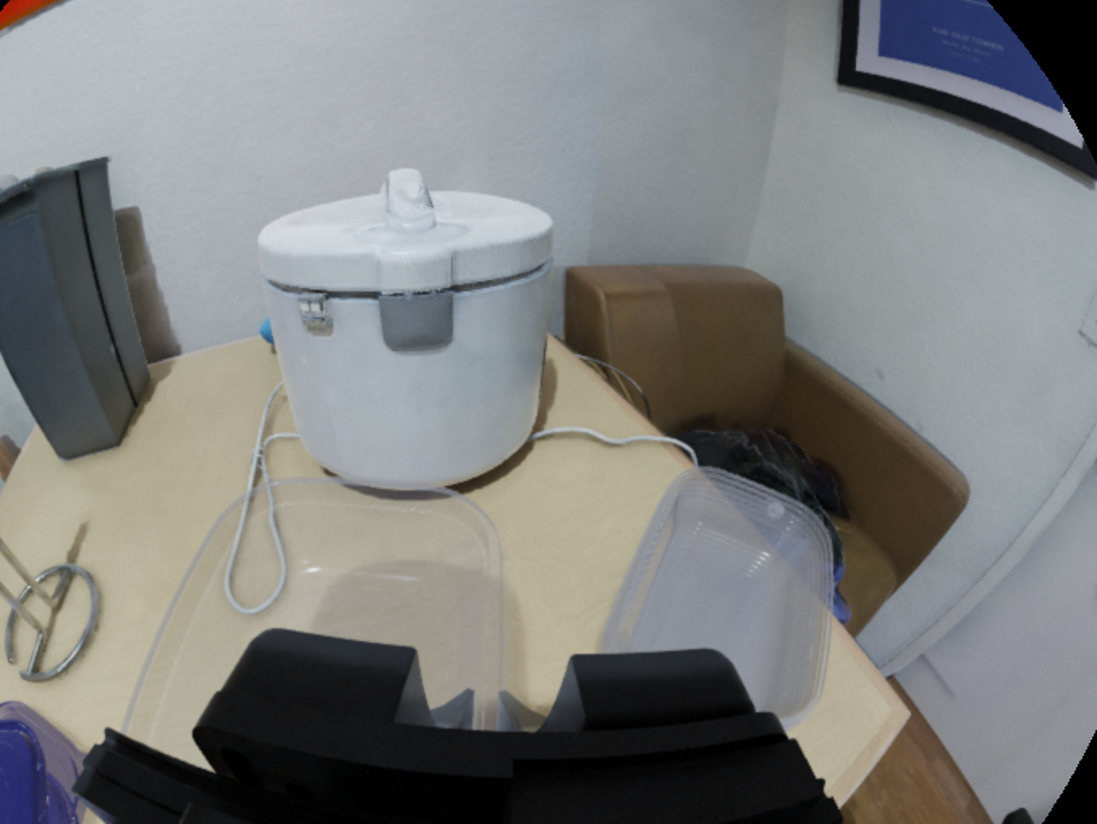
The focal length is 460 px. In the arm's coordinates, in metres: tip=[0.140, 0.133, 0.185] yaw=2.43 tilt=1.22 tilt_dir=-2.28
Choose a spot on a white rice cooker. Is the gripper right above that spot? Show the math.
White rice cooker: pixel (360, 339)
Going straight down, the gripper lands at: (480, 769)
Error right in the picture ≈ -0.100 m
Error up in the picture ≈ 0.223 m
Picture right, in the arm's axes = (cos(yaw), sin(yaw)) = (cos(2.43), sin(2.43)) = (-0.757, 0.653)
Picture up, in the arm's axes = (-sin(yaw), cos(yaw)) = (-0.653, -0.757)
Move = error right * picture right + error up * picture up = -0.100 * (-0.757, 0.653) + 0.223 * (-0.653, -0.757) = (-0.070, -0.234) m
Target = tip + move = (0.140, 0.133) + (-0.070, -0.234) = (0.070, -0.101) m
Length of the move = sqrt((-0.070)^2 + (-0.234)^2) = 0.244 m
Lined up (within 0.02 m)? 0.244 >= 0.02, so no
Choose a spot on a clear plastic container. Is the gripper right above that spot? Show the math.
Clear plastic container: pixel (767, 572)
Going straight down, the gripper lands at: (480, 769)
Error right in the picture ≈ 0.231 m
Error up in the picture ≈ 0.139 m
Picture right, in the arm's axes = (cos(yaw), sin(yaw)) = (cos(2.43), sin(2.43)) = (-0.757, 0.653)
Picture up, in the arm's axes = (-sin(yaw), cos(yaw)) = (-0.653, -0.757)
Move = error right * picture right + error up * picture up = 0.231 * (-0.757, 0.653) + 0.139 * (-0.653, -0.757) = (-0.266, 0.046) m
Target = tip + move = (0.140, 0.133) + (-0.266, 0.046) = (-0.126, 0.179) m
Length of the move = sqrt((-0.266)^2 + 0.046^2) = 0.270 m
Lined up (within 0.02 m)? 0.270 >= 0.02, so no
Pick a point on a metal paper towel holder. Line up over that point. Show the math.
Metal paper towel holder: pixel (25, 575)
Going straight down, the gripper lands at: (480, 769)
Error right in the picture ≈ -0.410 m
Error up in the picture ≈ 0.039 m
Picture right, in the arm's axes = (cos(yaw), sin(yaw)) = (cos(2.43), sin(2.43)) = (-0.757, 0.653)
Picture up, in the arm's axes = (-sin(yaw), cos(yaw)) = (-0.653, -0.757)
Move = error right * picture right + error up * picture up = -0.410 * (-0.757, 0.653) + 0.039 * (-0.653, -0.757) = (0.285, -0.297) m
Target = tip + move = (0.140, 0.133) + (0.285, -0.297) = (0.425, -0.164) m
Length of the move = sqrt(0.285^2 + (-0.297)^2) = 0.412 m
Lined up to begin with (within 0.02 m)? 0.412 >= 0.02, so no
